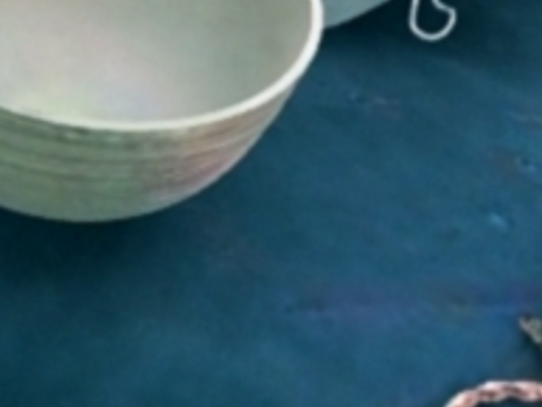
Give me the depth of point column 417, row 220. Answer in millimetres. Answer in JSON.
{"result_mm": 416}
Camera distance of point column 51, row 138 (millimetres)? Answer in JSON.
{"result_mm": 311}
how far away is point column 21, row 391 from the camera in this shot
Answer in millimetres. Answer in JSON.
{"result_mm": 342}
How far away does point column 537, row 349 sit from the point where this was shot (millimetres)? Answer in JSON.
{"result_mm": 387}
